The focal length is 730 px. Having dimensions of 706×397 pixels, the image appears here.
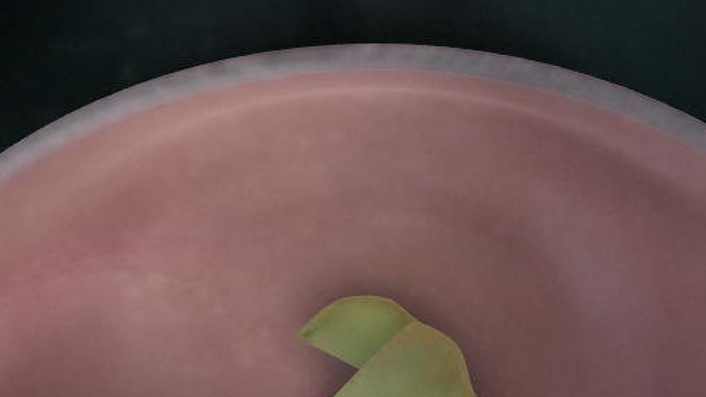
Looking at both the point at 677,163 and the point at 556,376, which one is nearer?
the point at 677,163

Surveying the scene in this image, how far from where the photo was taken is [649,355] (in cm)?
13.7

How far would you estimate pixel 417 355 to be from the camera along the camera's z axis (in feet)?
0.467

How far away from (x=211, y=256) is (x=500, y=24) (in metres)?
0.073

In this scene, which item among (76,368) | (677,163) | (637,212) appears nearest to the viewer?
(677,163)

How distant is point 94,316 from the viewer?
134 millimetres

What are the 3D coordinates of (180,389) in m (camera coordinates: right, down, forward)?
(-0.036, 0.040, 0.154)

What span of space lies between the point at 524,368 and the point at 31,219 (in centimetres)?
10.3

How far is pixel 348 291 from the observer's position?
0.502ft

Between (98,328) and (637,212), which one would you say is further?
(98,328)

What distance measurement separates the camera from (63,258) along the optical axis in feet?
0.387

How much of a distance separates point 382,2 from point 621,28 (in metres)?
0.047

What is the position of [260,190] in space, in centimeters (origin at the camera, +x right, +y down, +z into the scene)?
(-1.7, -0.2, 13.4)

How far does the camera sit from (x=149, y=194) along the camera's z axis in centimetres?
12.0

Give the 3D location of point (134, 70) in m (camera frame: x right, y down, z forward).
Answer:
(-0.044, -0.026, 0.148)

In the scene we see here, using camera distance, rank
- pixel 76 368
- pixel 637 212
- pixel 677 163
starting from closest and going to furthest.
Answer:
pixel 677 163 < pixel 637 212 < pixel 76 368

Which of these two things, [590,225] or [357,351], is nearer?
[590,225]

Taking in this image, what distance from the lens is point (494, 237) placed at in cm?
14.2

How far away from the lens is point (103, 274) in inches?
5.10

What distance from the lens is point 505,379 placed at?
0.511 ft

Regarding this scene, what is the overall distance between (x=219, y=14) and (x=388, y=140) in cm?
4.6

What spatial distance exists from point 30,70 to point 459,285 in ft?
0.321
